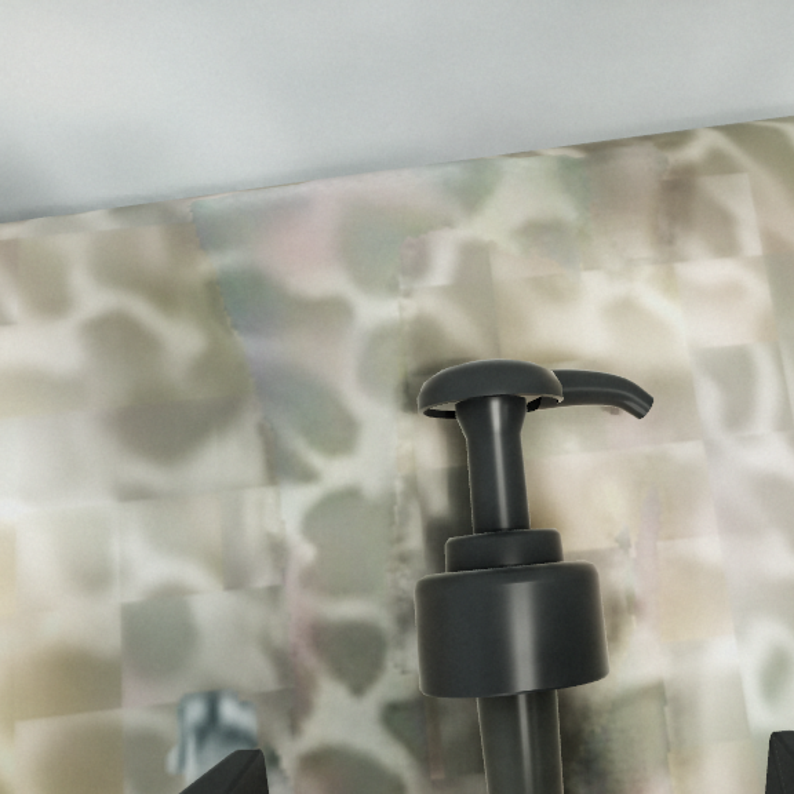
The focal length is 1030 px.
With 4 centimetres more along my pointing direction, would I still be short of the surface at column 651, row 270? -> yes
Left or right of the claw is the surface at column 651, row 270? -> right
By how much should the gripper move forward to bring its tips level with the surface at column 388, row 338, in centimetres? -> 9.9 centimetres
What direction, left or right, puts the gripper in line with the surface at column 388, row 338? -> left
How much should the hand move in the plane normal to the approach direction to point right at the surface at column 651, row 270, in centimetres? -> right: 2.8 centimetres, then up: 3.1 centimetres
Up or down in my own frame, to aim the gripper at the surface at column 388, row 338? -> up
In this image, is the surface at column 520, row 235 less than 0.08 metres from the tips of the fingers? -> no
